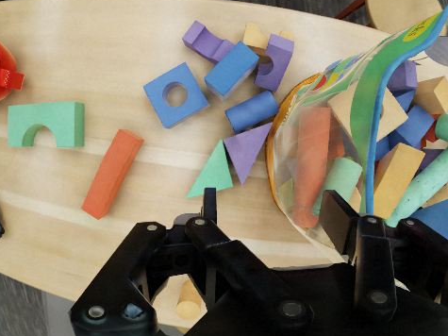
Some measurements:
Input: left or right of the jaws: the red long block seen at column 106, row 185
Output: From what I can see, left.
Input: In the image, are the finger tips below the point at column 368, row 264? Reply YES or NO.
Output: NO.
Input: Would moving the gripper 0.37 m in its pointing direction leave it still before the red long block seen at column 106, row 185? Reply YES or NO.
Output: NO.
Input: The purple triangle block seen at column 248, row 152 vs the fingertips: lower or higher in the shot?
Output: In the shot, the purple triangle block seen at column 248, row 152 appears higher than the fingertips.
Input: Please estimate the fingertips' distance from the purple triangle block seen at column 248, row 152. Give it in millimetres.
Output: I'd put it at 265 mm.
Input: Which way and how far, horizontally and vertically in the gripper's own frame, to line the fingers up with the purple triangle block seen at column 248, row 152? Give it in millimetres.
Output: To line the gripper up with the purple triangle block seen at column 248, row 152 in its own frame, it should move 18 mm right and 48 mm down.
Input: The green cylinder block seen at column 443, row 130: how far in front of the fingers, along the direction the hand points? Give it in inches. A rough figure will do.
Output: Roughly 6 in.
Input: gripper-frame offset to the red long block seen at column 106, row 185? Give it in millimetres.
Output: It's 203 mm left, 100 mm down and 255 mm forward.
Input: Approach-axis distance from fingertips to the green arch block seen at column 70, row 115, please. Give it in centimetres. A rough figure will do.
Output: 28 cm in the pointing direction.
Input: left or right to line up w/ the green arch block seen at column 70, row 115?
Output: The answer is left.
